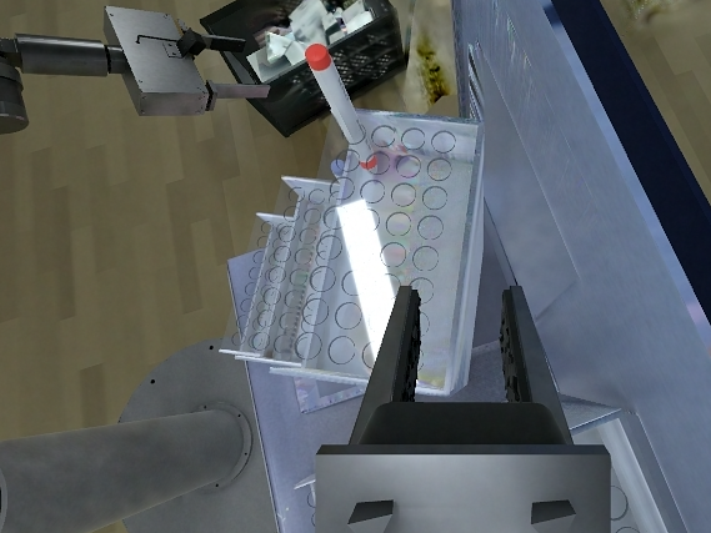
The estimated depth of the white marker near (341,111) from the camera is 24 centimeters.
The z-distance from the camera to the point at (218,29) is 163 centimeters.
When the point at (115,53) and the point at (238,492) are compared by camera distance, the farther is the point at (238,492).
